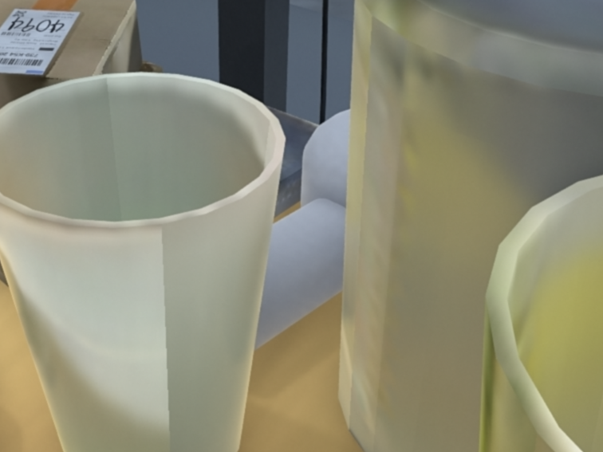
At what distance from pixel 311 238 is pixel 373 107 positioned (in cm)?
9.9

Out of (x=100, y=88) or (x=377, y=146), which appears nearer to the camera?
(x=377, y=146)

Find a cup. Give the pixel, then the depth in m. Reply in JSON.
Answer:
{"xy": [130, 348], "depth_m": 0.200}

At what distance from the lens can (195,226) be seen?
7.20 inches

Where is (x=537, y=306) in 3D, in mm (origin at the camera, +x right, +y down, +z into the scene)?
(41, 14, 159)

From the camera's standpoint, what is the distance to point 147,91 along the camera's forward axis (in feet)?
0.774

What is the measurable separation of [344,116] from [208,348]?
14.9 cm

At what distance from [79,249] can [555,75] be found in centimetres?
9.8

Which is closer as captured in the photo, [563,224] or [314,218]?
[563,224]

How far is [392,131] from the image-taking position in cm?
19.6

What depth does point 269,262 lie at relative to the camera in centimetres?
28.2

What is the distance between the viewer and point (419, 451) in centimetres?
23.5

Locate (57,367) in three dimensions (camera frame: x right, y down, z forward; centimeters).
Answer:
(-5.8, 3.4, 21.2)

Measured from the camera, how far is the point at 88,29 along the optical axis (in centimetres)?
96.9

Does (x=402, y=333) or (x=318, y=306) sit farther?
(x=318, y=306)

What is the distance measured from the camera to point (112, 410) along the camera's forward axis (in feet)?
0.704

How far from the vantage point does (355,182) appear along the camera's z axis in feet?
0.730
